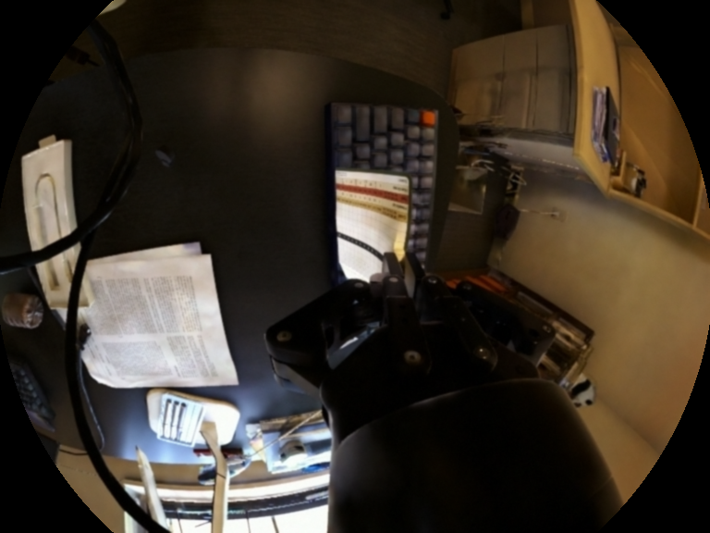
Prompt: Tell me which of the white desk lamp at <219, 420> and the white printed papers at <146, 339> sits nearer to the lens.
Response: The white printed papers

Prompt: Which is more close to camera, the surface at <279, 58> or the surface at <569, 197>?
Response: The surface at <279, 58>

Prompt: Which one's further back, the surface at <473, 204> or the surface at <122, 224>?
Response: The surface at <473, 204>

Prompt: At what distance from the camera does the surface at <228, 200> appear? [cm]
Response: 23.7 cm

